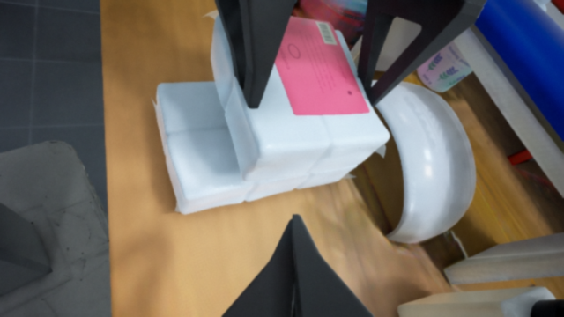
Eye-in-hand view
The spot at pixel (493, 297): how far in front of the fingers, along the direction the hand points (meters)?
0.028 meters
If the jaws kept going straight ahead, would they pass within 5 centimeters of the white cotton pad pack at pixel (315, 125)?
yes
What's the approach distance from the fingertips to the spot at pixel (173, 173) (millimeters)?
70 millimeters
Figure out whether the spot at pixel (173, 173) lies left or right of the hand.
left
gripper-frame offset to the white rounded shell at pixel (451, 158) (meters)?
right by 0.138 meters, down by 0.037 meters, forward by 0.128 meters
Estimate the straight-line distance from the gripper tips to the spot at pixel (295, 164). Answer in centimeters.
5.0 centimeters
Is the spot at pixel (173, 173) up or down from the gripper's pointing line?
down
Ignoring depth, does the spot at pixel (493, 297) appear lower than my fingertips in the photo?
yes
